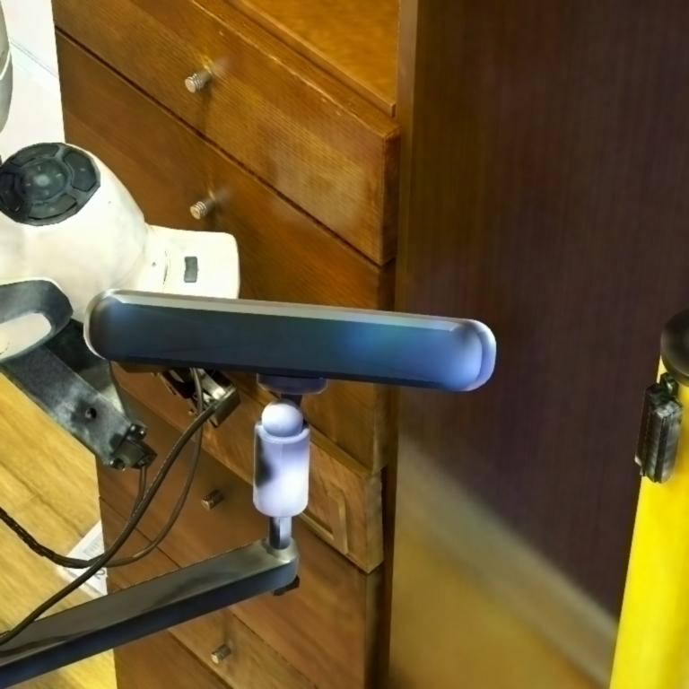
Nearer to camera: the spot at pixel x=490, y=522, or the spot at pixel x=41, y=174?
The spot at pixel x=41, y=174.
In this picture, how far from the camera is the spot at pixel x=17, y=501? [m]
2.82 meters.
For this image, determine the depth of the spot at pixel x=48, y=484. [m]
2.84 meters.
